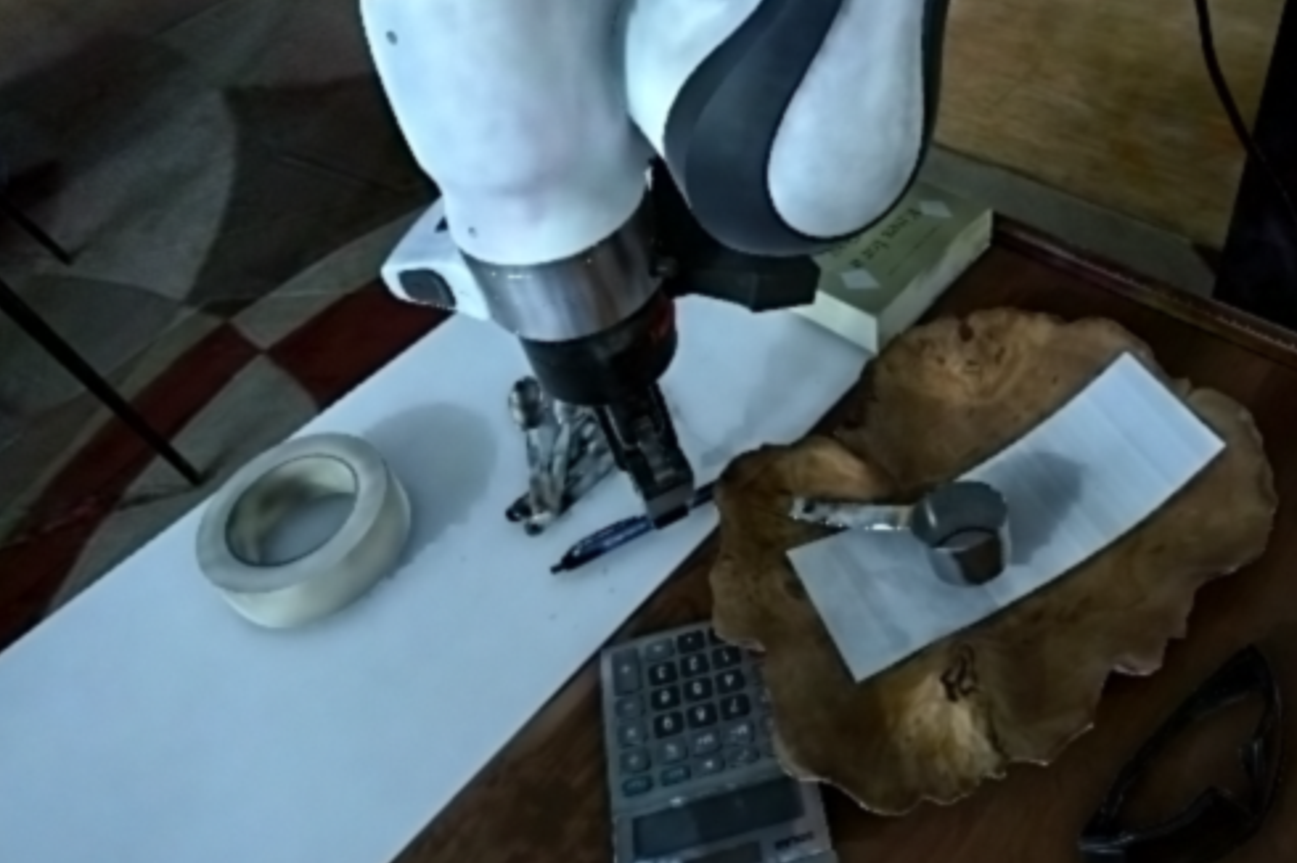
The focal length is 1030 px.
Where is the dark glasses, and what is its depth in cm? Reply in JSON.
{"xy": [1195, 843], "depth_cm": 44.5}
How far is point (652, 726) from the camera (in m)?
0.52
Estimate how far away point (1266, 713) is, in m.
0.47
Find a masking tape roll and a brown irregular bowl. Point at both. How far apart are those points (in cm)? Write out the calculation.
Masking tape roll: at (332, 469), depth ≈ 65.3 cm
Brown irregular bowl: at (888, 446), depth ≈ 59.9 cm
Difference across the image ≈ 34.9 cm
Depth difference = 65.3 − 59.9 = 5.4 cm
Straight-line distance = √(difference across the image² + depth difference²) = √(34.9² + 5.4²) = 35.3 cm
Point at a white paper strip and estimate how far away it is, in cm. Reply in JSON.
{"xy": [1068, 522], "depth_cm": 57.4}
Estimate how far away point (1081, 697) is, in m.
0.48
